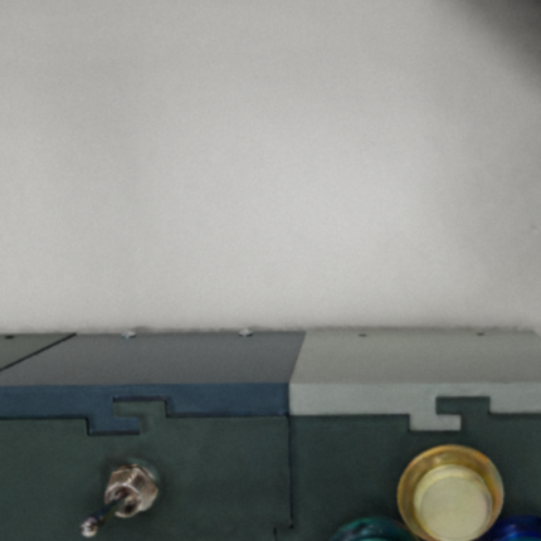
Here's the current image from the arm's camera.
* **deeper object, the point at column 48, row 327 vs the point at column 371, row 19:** the point at column 48, row 327
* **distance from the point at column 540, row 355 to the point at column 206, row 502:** 126mm
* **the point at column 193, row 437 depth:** 188mm
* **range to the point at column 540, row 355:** 200mm
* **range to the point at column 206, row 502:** 190mm
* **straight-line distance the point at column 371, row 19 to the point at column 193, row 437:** 178mm
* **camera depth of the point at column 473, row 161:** 242mm
